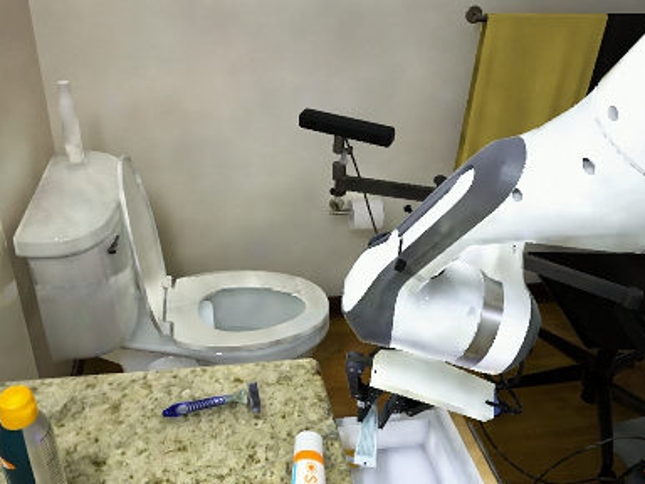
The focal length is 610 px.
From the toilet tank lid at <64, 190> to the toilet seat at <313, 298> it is 71.6 cm.
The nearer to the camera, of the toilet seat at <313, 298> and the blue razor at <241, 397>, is the blue razor.
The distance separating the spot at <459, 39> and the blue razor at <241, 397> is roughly 143.8 cm.
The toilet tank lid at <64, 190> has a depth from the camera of 137.1 cm.
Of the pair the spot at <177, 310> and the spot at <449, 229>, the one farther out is the spot at <177, 310>.
